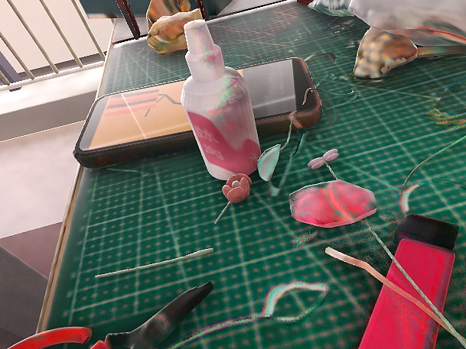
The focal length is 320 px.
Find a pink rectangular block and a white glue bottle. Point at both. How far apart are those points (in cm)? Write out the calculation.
Pink rectangular block: at (397, 337), depth ≈ 10.9 cm
White glue bottle: at (222, 153), depth ≈ 16.6 cm
Offset in the image plane ≈ 9.9 cm
Depth offset = 16.6 - 10.9 = 5.7 cm
Total distance = √(offset in the image plane² + depth offset²) = √(9.9² + 5.7²) = 11.4 cm
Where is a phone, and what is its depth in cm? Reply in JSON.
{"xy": [128, 113], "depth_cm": 22.5}
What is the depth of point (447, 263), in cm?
12.3
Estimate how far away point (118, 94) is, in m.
0.24
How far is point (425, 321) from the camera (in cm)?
11.1
